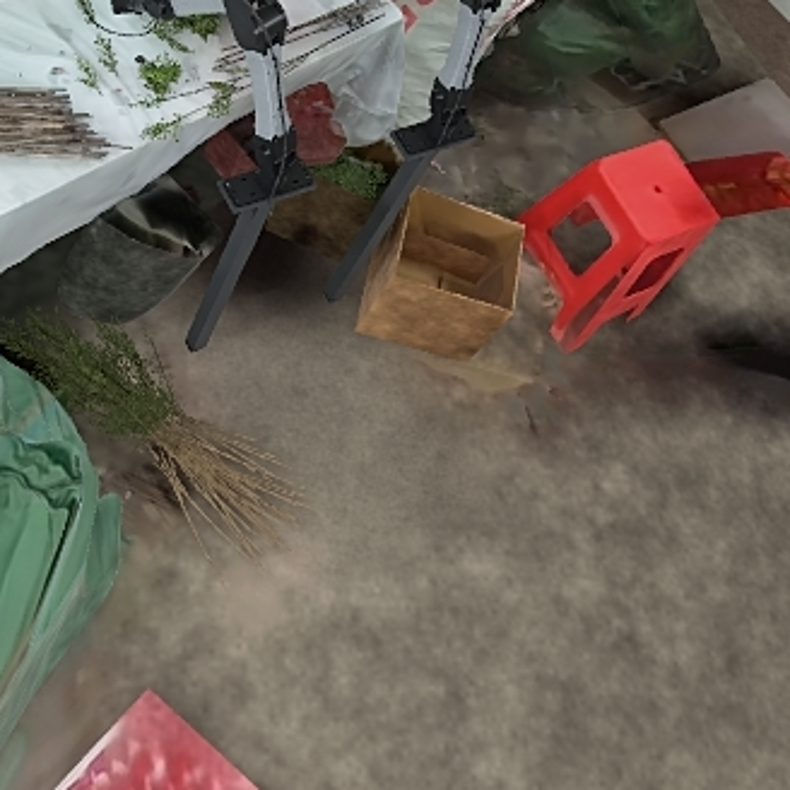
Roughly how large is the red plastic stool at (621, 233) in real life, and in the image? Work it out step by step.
Actual span ≈ 49.5 cm
Endpoints: (549, 283), (696, 183)
Span in the image = sqrt((696 - 549)^2 + (283 - 183)^2) = 178 px
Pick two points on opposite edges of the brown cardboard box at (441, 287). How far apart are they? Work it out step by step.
Actual span ≈ 43.1 cm
Endpoints: (423, 351), (465, 205)
Span in the image = sqrt((465 - 423)^2 + (351 - 205)^2) = 152 px
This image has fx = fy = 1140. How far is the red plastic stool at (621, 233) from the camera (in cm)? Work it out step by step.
Distance = focal length * actual span / span in the image = 1140 * 49.5 / 178 = 317.0 cm
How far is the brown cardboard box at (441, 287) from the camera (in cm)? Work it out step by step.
Distance = focal length * actual span / span in the image = 1140 * 43.1 / 152 = 323.2 cm
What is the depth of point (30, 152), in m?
2.331
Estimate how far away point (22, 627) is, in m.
2.262
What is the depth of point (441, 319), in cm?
317.6
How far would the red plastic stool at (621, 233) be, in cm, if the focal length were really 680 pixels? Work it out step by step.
Distance = focal length * actual span / span in the image = 680 * 49.5 / 178 = 189.1 cm
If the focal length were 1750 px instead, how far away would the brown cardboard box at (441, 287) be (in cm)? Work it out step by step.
Distance = focal length * actual span / span in the image = 1750 * 43.1 / 152 = 496.2 cm
